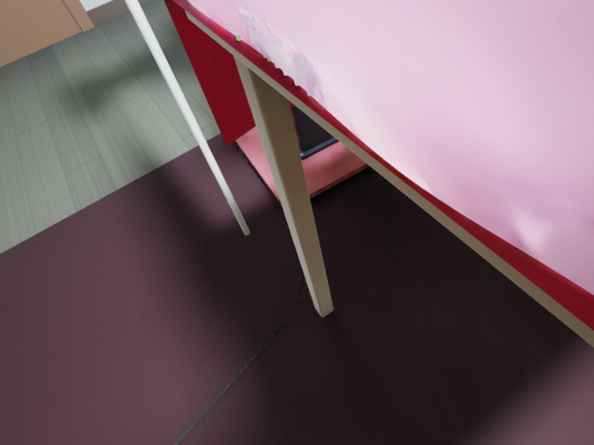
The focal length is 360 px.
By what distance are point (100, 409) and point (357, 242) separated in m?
0.758

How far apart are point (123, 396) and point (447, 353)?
76.2 cm

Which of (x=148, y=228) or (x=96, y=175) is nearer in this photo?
(x=148, y=228)

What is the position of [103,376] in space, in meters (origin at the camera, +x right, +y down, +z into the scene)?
(-0.484, 0.385, 0.892)

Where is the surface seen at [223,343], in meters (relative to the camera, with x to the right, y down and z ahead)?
(-0.184, 0.302, 0.891)

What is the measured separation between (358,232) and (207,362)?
0.523 metres

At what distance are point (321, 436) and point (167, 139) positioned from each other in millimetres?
1176

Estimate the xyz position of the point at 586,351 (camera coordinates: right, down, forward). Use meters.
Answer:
(0.608, 0.272, 0.750)

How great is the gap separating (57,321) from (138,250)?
283 millimetres

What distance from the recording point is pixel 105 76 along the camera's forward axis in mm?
1812

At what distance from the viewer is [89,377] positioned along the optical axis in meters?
0.897

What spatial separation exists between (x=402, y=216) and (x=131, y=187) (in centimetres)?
94.1

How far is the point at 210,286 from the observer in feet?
3.254

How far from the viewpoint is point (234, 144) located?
1325mm

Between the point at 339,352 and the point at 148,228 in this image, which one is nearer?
the point at 339,352

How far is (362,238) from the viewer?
3.283 ft

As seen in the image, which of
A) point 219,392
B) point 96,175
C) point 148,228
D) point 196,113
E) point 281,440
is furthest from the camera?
point 196,113

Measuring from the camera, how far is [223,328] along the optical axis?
913 mm

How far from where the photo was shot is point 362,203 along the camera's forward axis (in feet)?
3.514

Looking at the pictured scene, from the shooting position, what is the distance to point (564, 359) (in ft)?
2.455

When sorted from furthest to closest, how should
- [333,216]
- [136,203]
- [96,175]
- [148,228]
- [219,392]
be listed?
[96,175], [136,203], [148,228], [333,216], [219,392]

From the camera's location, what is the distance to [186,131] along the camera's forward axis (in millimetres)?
1431

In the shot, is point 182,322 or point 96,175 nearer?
point 182,322
